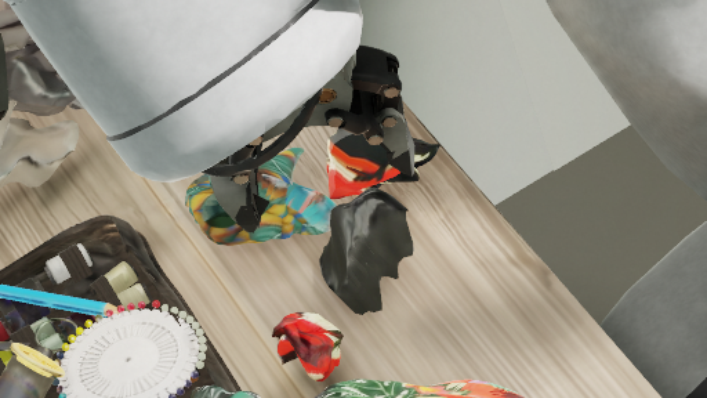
true distance the blue pencil at pixel [93, 310] to point [276, 149]: 0.7 ft
range to the dark fabric scrap at pixel [352, 274]: 4.9 ft
Distance (the small white thread spool at pixel [57, 272], point [648, 29]): 1.3 ft
